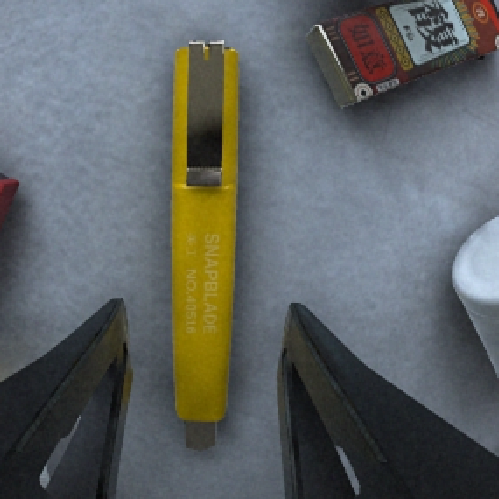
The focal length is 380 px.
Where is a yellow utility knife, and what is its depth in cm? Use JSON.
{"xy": [207, 245], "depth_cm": 9.9}
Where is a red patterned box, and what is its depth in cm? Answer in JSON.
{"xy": [400, 56], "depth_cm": 8.6}
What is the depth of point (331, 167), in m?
0.104
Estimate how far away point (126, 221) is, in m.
0.109
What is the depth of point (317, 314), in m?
0.115
